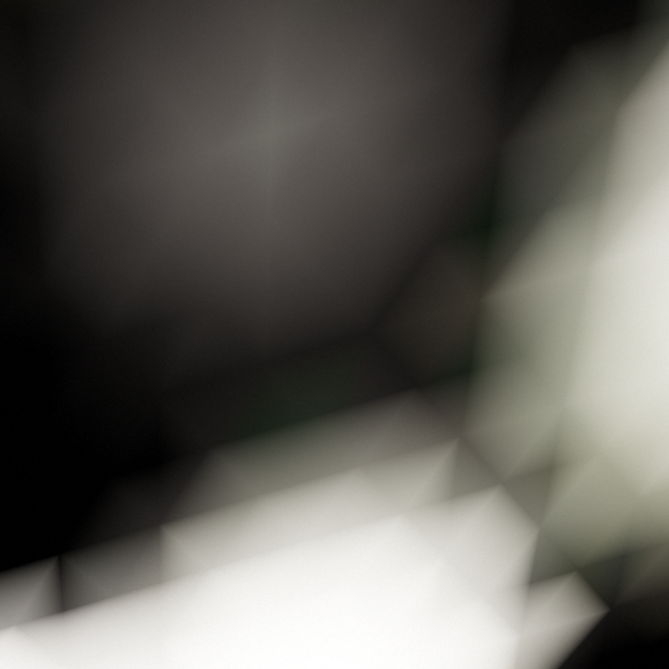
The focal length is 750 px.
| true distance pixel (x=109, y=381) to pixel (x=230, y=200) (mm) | 60 |
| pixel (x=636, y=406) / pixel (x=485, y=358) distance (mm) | 49 |
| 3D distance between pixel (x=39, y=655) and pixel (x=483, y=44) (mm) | 219 |
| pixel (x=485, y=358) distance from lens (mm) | 213 |
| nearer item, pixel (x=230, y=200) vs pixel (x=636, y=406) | pixel (x=230, y=200) |
